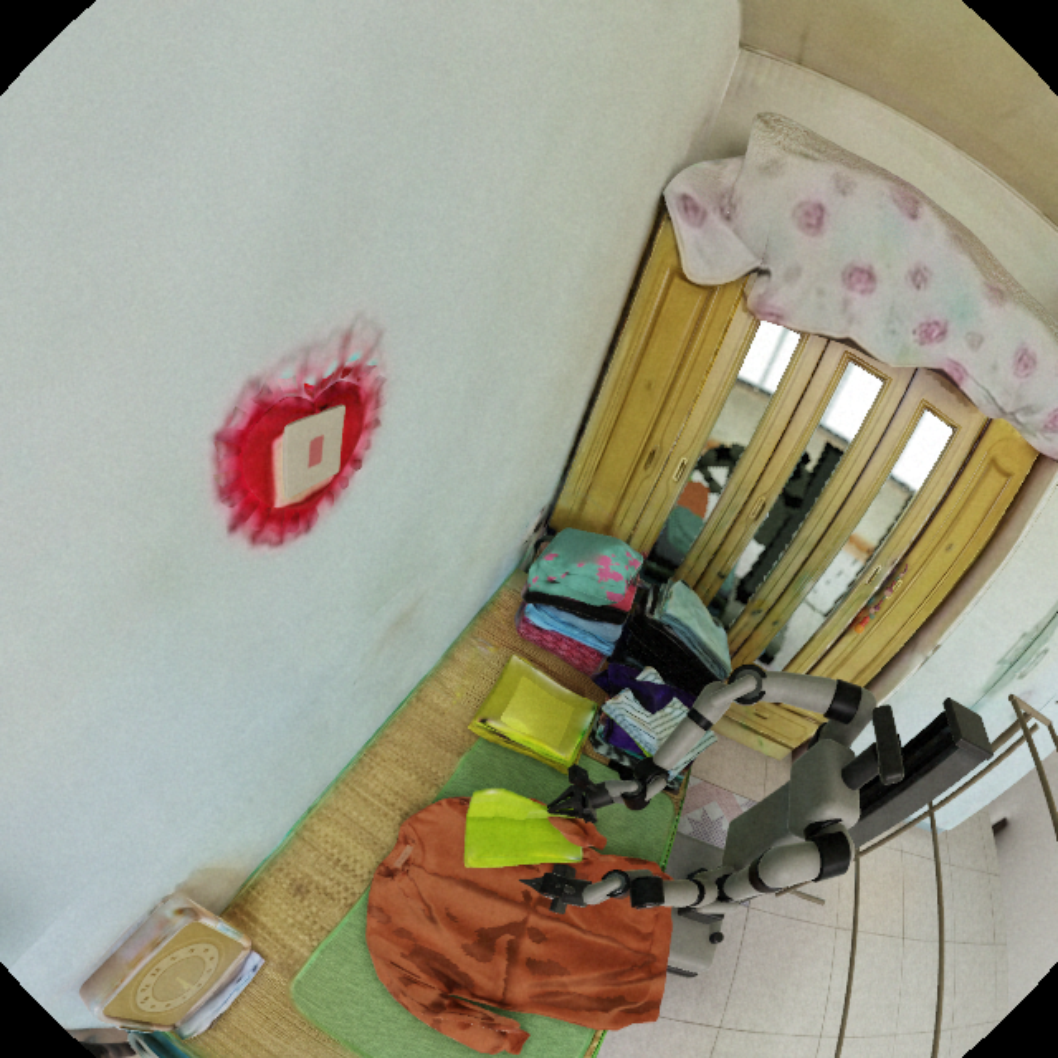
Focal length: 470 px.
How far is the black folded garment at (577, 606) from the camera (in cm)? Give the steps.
True span: about 33.8 cm
Opposite edges: (520, 590), (624, 620)
Span in pixels = sqrt((624 - 520)^2 + (620 - 590)^2) = 108 px
Depth = focal length * true span / span in pixels = 470 * 33.8 / 108 = 147.1 cm
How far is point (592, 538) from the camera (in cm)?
151.4
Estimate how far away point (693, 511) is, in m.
1.536
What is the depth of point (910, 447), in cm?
113.0
